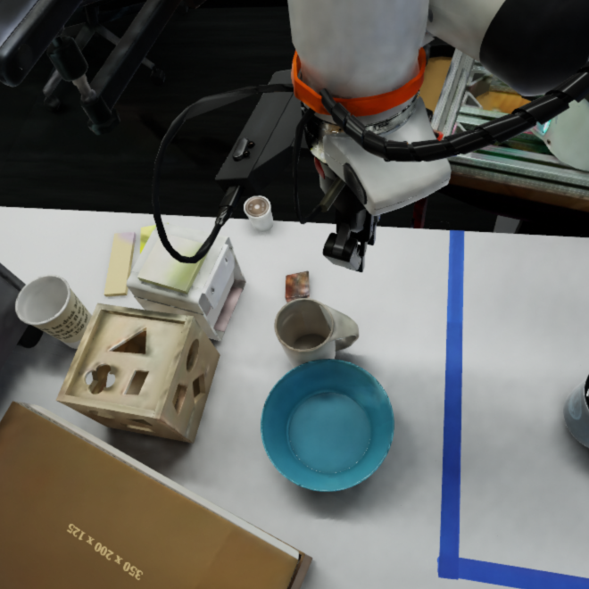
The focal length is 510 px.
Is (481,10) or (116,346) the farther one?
(116,346)

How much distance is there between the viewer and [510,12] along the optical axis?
0.961ft

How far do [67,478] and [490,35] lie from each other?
1.956ft

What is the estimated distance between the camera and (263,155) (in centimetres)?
41.4

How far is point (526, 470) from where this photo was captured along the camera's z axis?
26.35 inches

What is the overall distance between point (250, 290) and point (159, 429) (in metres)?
0.274

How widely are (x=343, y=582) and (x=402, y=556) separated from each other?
0.271 feet

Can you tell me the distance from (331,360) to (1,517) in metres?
0.442

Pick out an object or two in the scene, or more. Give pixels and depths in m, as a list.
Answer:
- blue bowl (341, 405): 0.737 m
- mug (311, 328): 0.783 m
- wooden shape sorter (123, 364): 0.664 m
- paper cup (62, 315): 0.737 m
- cardboard box (135, 563): 0.536 m

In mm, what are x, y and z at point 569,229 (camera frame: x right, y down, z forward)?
(496, -116, 923)

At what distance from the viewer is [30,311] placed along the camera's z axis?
0.771 meters

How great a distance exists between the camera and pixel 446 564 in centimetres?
62.8

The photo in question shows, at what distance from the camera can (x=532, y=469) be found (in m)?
0.669

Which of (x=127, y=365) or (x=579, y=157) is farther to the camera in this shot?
(x=579, y=157)

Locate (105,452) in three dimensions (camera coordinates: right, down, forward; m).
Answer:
(-0.221, 0.185, 0.588)

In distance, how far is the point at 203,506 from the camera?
552mm

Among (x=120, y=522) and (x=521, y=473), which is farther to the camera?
(x=521, y=473)

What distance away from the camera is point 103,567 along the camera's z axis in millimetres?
540
